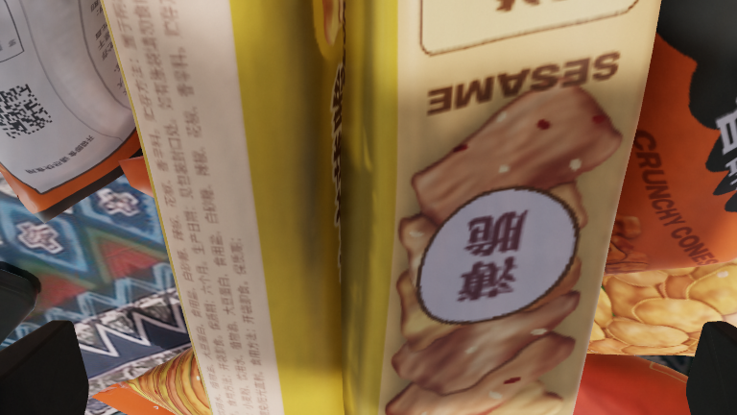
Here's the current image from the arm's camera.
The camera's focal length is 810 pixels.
How far forward, along the gripper's axis, is the point at (623, 76) from the tips of the jaws? Answer in a sentence.
The remaining forward travel before the fingers are even with the point at (623, 76) is 2.2 centimeters.
Moving forward 1.1 centimeters along where it's aimed, does the hand stay short of the point at (541, 397)?
yep
Checking alignment with the point at (463, 236): does the arm go left or right? Answer in a sentence.
The lateral correction needed for the point at (463, 236) is to the right.
Work out how far the point at (463, 236) is from the camera's viewpoint. Answer in a sentence.
The distance between the lens and the point at (463, 236) is 13.3 centimeters.
